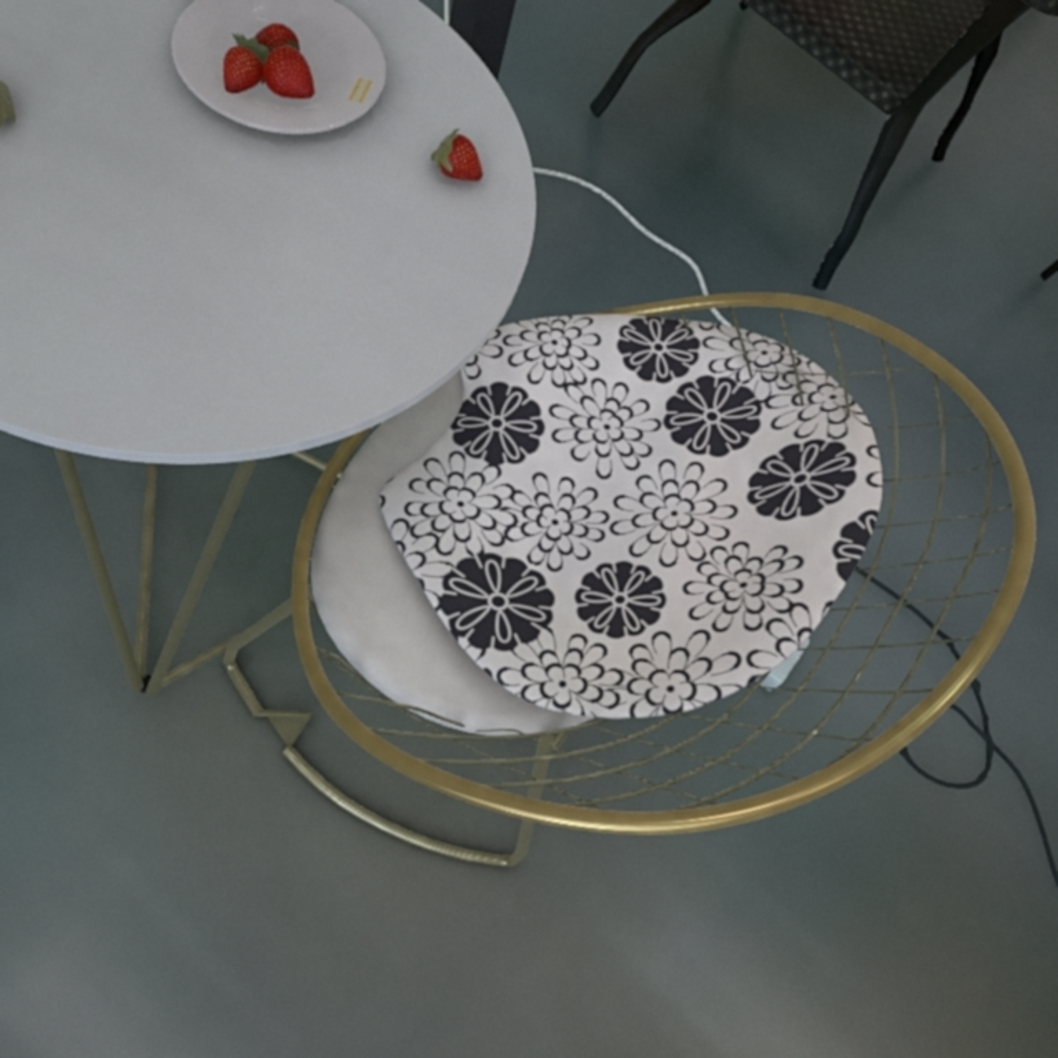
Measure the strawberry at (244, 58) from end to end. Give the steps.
Actual span ≈ 3.9 cm
Edges: (237, 93), (249, 38)
Span in the image = √((249 − 237)² + (93 − 38)²) = 56 px
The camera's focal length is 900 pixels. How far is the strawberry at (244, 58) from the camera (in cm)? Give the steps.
Distance from the camera = focal length × actual span / span in the image = 900 × 3.9 / 56 = 62.7 cm
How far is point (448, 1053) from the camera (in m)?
1.055
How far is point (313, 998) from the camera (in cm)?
104.5
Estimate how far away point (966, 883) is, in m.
1.292
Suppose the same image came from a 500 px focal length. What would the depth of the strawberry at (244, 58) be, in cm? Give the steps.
Distance from the camera = focal length × actual span / span in the image = 500 × 3.9 / 56 = 34.8 cm
